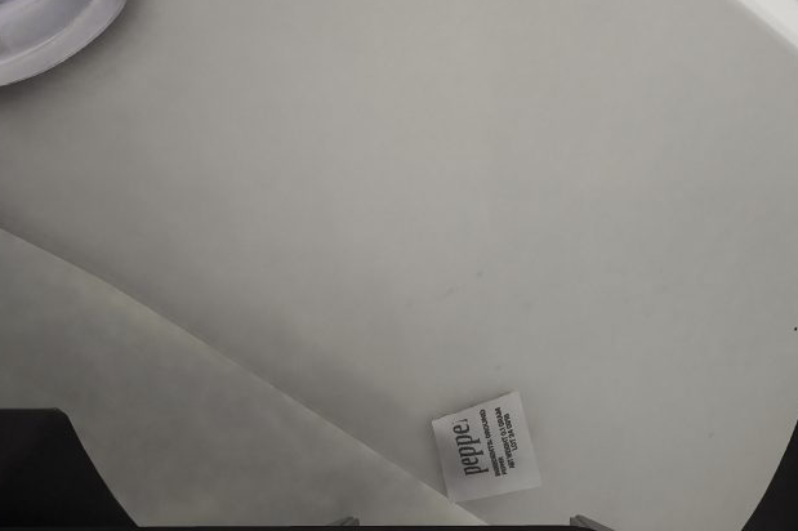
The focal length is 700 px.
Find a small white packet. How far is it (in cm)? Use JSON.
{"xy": [484, 445], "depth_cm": 19.1}
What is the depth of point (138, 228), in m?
0.183
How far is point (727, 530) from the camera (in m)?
0.200
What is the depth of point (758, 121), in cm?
17.6
